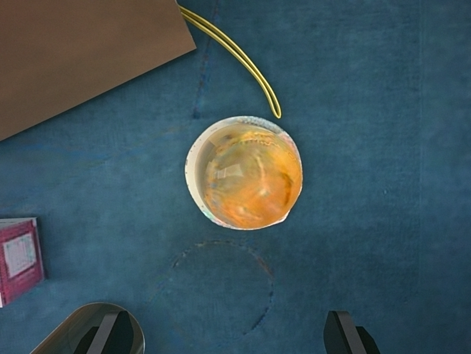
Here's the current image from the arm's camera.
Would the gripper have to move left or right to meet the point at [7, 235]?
Left
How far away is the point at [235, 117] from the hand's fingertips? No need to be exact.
5 in
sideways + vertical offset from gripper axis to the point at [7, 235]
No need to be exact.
7 in to the left, then 1 in down
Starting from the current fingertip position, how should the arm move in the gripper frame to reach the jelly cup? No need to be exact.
0 in to the right, then 1 in up, then 2 in forward
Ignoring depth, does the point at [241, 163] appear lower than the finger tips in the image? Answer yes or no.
No
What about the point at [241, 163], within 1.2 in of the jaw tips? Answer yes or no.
No
